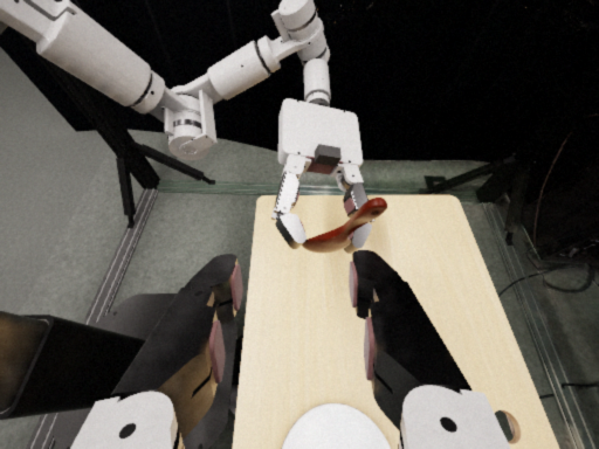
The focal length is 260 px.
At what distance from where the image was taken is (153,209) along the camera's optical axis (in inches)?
58.48

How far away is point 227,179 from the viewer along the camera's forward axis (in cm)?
160.7

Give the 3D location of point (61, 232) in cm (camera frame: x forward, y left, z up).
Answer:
(140.6, 130.0, -4.2)

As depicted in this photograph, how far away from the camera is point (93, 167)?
1652 millimetres

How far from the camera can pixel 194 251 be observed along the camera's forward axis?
53.11 inches

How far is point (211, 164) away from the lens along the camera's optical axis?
1.673m

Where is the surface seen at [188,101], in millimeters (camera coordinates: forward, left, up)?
(577, 248, 276)

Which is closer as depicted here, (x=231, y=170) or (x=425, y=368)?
(x=425, y=368)

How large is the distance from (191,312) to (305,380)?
46.8cm

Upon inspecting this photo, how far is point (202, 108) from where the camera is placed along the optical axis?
0.569 metres

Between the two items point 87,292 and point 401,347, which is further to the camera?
point 87,292

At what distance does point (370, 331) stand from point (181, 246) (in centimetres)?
140.2

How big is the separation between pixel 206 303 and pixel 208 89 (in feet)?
1.923

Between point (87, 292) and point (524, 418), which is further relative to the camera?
point (87, 292)

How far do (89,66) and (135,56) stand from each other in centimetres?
7.9

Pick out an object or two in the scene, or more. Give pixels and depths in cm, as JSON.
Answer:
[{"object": "brown wooden utensil", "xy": [360, 218], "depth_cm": 29.2}]

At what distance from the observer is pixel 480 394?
0.310ft

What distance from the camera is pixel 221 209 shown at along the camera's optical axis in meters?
1.488
